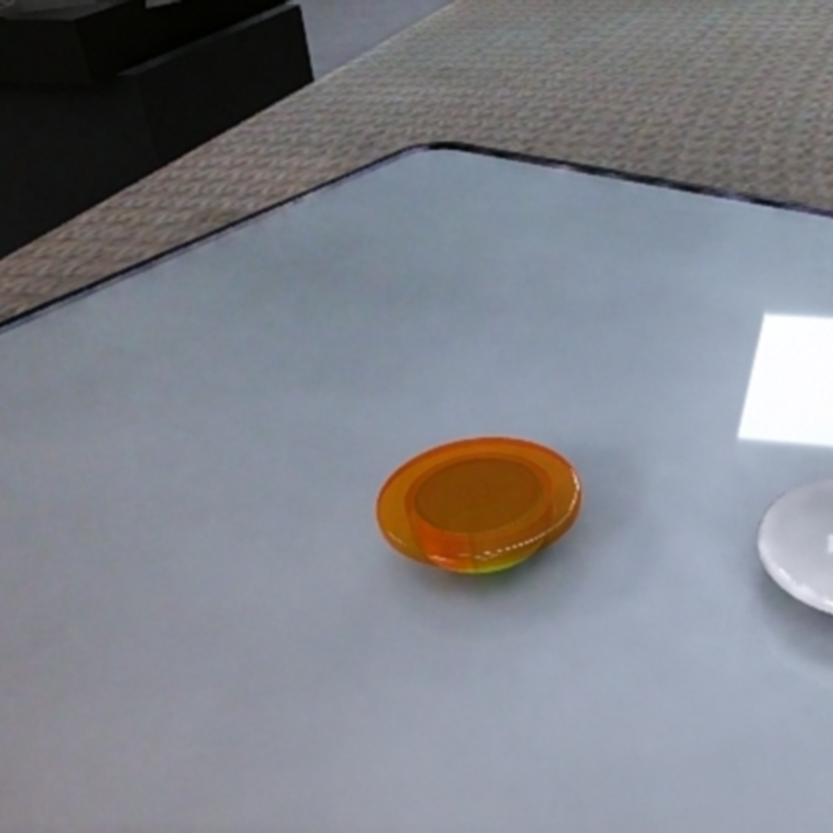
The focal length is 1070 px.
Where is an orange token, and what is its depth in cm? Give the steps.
Pixel: (467, 502)
Endpoints: (377, 505), (581, 505)
Apparent size = 581 − 377 = 204 px
Real size ≈ 3.0 cm
Distance from the camera = focal length × real size / apparent size = 1070 × 3.0 / 204 = 15.7 cm
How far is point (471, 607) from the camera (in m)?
0.149
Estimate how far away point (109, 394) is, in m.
0.207
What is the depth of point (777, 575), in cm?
14.0
